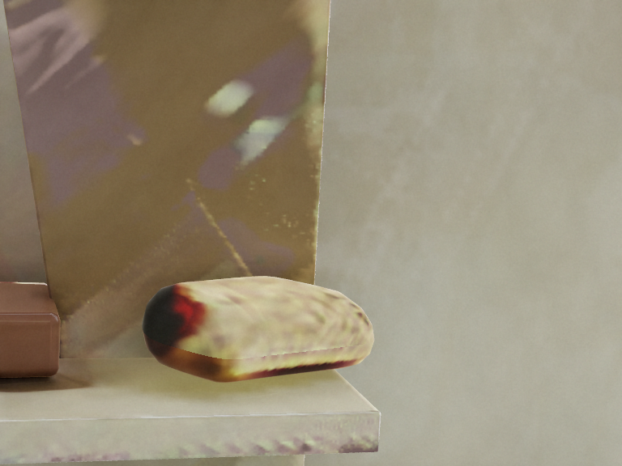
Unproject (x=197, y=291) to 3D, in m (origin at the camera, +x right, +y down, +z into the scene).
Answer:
(-0.039, 0.020, 0.397)

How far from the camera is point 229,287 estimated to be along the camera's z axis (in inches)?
16.03

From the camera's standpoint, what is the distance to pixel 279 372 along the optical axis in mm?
399

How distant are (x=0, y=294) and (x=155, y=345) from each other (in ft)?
0.245

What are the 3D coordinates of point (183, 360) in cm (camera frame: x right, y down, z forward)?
(-4.3, 4.3, 38.5)

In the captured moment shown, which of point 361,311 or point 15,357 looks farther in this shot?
point 361,311

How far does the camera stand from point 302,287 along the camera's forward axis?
1.387ft

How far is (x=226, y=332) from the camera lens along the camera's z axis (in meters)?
0.384

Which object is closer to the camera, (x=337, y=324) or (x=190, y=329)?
(x=190, y=329)

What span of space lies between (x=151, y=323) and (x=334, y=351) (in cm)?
6.6

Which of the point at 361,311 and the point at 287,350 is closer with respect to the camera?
the point at 287,350

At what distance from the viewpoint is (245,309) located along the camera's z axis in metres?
0.394

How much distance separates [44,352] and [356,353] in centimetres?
11.1

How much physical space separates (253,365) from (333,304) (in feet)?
0.145

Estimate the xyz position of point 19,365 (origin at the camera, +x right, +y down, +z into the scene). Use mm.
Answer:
(-100, 46, 396)

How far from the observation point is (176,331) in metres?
0.385

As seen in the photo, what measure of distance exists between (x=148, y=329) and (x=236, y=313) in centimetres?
3.0

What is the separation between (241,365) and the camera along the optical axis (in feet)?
1.263

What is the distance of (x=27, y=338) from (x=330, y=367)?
0.351ft

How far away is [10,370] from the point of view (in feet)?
1.294

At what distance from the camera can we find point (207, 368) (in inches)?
15.10
